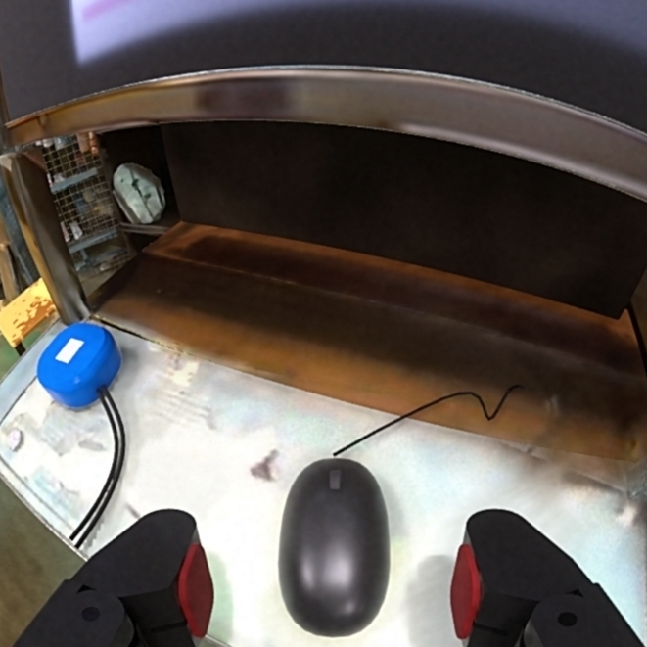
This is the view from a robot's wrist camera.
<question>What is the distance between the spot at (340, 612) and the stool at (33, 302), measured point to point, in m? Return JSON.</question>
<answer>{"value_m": 1.621}</answer>
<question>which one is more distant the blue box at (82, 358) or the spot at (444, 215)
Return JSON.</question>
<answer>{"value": "spot at (444, 215)"}</answer>
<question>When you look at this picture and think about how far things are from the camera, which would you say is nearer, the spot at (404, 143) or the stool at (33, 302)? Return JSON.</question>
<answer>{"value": "spot at (404, 143)"}</answer>
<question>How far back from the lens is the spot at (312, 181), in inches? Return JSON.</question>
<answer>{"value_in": 14.0}</answer>
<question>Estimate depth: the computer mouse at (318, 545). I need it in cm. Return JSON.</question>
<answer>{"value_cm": 15.1}</answer>
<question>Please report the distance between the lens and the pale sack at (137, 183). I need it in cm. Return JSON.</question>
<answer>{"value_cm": 134.1}</answer>
